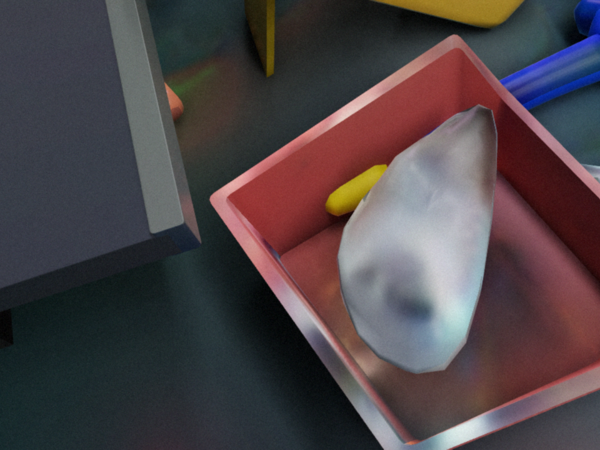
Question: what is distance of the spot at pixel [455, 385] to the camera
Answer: 24.7 centimetres

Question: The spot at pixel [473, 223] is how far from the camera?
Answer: 20.7 centimetres

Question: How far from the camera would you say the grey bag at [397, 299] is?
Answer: 20.0 centimetres

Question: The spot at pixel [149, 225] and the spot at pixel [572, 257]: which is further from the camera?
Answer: The spot at pixel [572, 257]

